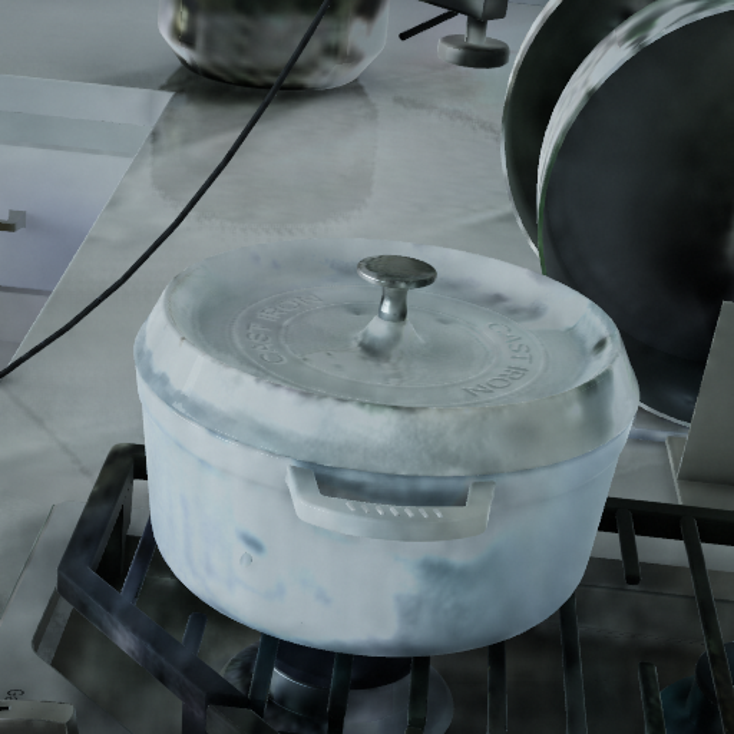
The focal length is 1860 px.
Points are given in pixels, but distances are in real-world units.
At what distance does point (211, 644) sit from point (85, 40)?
1.265m

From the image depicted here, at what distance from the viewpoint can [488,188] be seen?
171.5cm

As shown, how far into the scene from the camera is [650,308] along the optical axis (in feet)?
4.313

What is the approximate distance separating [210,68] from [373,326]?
1126 millimetres

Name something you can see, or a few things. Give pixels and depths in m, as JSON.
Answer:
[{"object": "dutch oven lid", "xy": [277, 380], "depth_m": 0.839}, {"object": "hob grate", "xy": [78, 574], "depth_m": 0.900}, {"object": "lidded dutch oven", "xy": [364, 568], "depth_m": 0.814}]

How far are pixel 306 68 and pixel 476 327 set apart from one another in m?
1.063

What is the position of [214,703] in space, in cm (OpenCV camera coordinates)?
(-6.7, 14.7, 81.6)

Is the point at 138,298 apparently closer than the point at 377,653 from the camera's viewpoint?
No

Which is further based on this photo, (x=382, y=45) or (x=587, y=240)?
(x=382, y=45)

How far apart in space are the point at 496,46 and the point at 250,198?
1.932 feet

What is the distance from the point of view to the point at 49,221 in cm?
200.6

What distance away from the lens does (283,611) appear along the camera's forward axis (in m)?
0.835

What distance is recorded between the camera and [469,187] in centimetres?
171.4

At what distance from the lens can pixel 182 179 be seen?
165.4 cm

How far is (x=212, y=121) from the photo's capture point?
1.841m

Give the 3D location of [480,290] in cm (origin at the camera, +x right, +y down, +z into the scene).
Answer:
(5.9, -4.0, 96.8)

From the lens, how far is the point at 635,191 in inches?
50.51

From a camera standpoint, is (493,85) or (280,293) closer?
(280,293)
